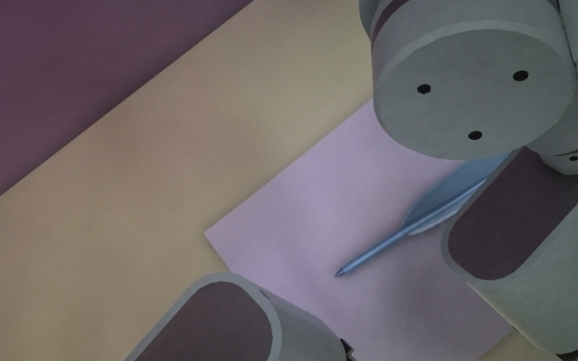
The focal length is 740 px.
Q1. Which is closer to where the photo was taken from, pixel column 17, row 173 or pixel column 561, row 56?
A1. Pixel column 561, row 56.

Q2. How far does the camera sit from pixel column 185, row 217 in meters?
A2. 0.58m.

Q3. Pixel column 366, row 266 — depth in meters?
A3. 0.54m.

